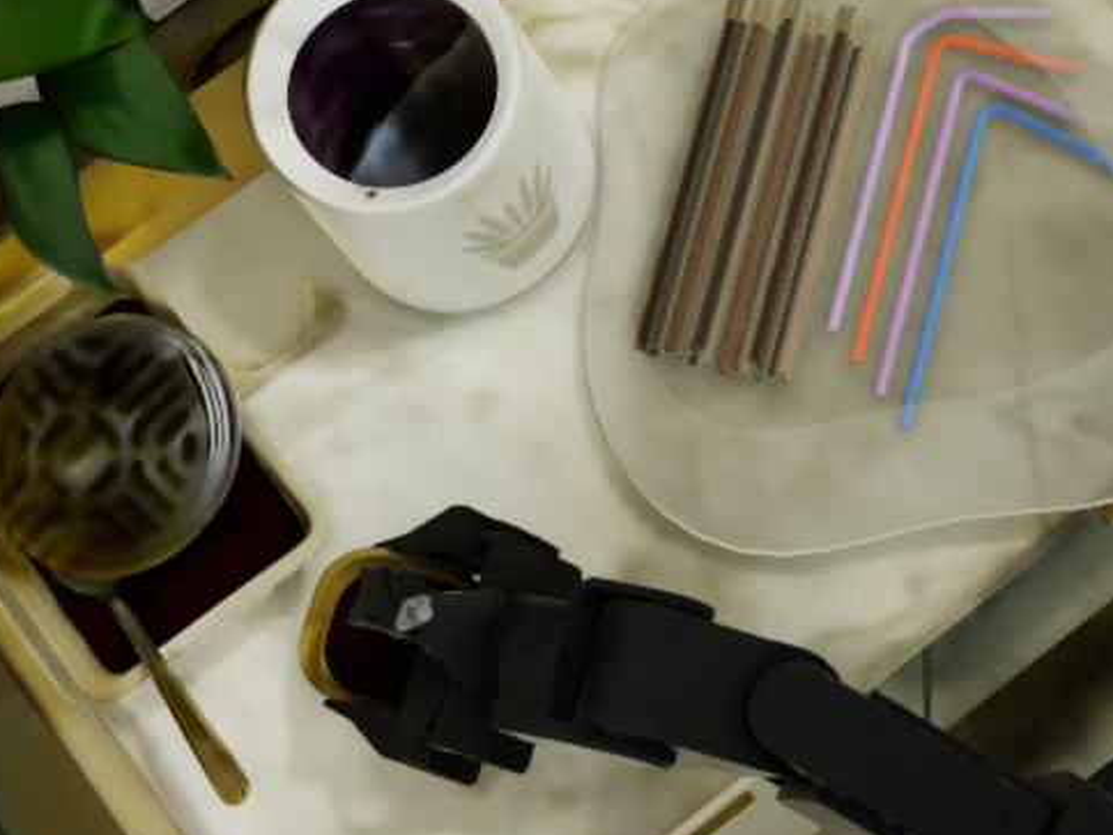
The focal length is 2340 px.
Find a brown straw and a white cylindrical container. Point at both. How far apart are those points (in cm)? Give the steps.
Brown straw: pixel (720, 274), depth ≈ 120.0 cm
White cylindrical container: pixel (463, 132), depth ≈ 122.7 cm
Gap in the image plane ≈ 15.7 cm
Depth gap = 122.7 − 120.0 = 2.7 cm
Total distance = √(gap in the image plane² + depth gap²) = √(15.7² + 2.7²) = 15.9 cm
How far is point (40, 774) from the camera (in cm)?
104.6
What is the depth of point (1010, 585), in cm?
144.0
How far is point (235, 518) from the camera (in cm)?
114.7
